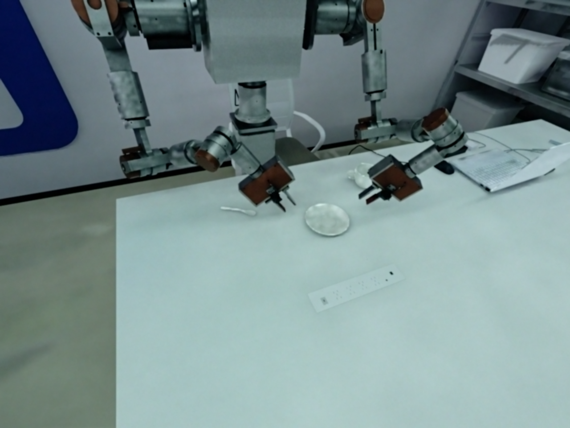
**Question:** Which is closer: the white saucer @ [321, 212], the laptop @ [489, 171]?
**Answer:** The white saucer is in front.

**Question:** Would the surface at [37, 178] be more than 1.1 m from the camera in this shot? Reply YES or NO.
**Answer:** YES

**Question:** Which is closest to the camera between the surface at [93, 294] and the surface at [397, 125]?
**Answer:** I'd say the surface at [397, 125].

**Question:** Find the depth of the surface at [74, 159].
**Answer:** 1.880 m from the camera.

